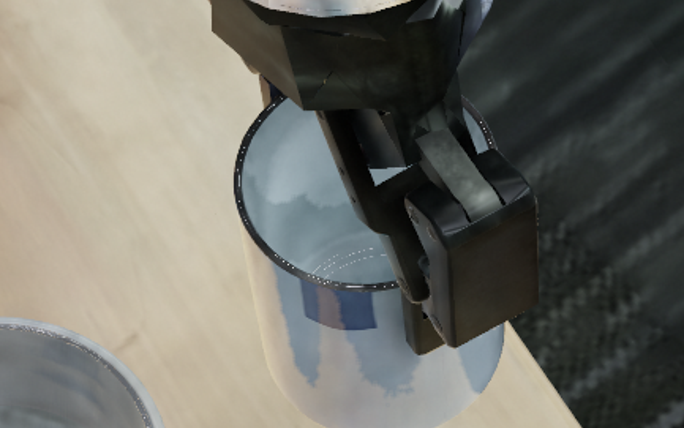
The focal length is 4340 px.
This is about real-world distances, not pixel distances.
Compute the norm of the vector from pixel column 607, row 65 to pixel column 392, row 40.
Roughly 5.0 feet.
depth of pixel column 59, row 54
Roughly 4.6 feet.
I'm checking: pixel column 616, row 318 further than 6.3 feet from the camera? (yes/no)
Yes.
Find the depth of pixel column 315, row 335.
Roughly 3.9 feet.
